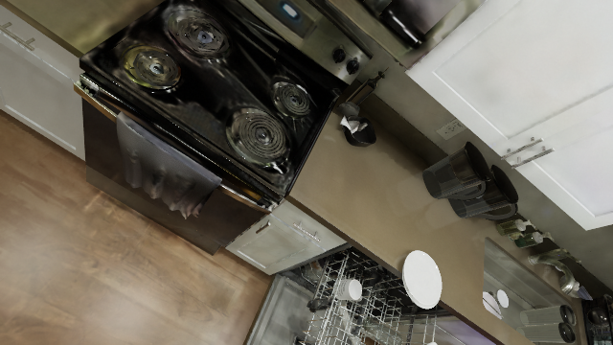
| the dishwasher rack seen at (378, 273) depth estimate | 155 cm |
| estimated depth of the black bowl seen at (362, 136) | 148 cm |
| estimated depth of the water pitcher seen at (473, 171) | 137 cm |
